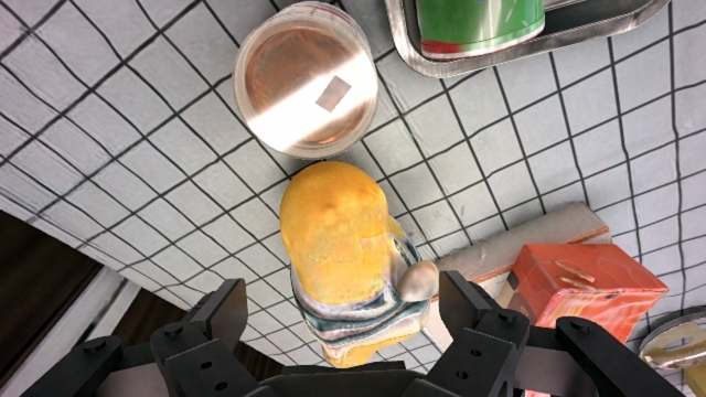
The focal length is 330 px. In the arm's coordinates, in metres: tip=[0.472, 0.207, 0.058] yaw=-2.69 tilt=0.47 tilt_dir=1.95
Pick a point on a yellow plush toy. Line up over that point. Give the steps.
Yellow plush toy: at (338, 297)
Spot straight below the gripper: (346, 138)
Gap right in the picture ≈ -0.007 m
Gap up in the picture ≈ -0.073 m
Picture right, in the arm's axes = (cos(yaw), sin(yaw)) = (cos(-2.69), sin(-2.69)) = (-0.900, -0.436)
Picture up, in the arm's axes = (-sin(yaw), cos(yaw)) = (0.436, -0.900)
Move = gap right × picture right + gap up × picture up = -0.007 × (-0.900, -0.436) + (-0.073) × (0.436, -0.900) = (-0.026, 0.069) m
New position = tip + move = (0.472, 0.207) + (-0.026, 0.069) = (0.446, 0.276) m
Distance to move = √((-0.026)² + 0.069²) = 0.074 m
Already lined up (within 0.02 m)? 0.074 ≥ 0.02, so no
